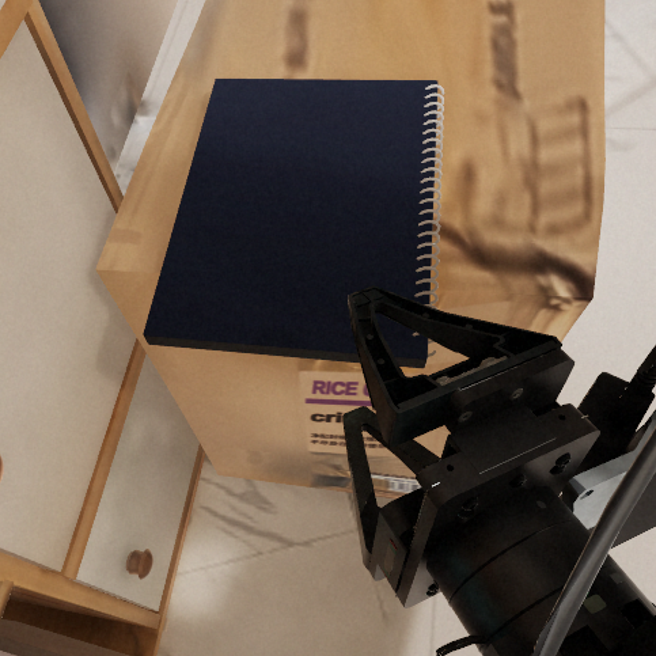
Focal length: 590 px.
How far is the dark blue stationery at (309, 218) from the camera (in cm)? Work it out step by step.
Physical size ~ 15.7 cm
Edges: (176, 214), (438, 222)
Apparent size = sqrt((438 - 176)**2 + (222 - 214)**2) = 262 px
Depth = focal length * physical size / apparent size = 590 * 15.7 / 262 = 35.4 cm
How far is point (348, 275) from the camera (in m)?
0.334
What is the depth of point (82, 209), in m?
0.371
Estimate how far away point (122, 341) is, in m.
0.452
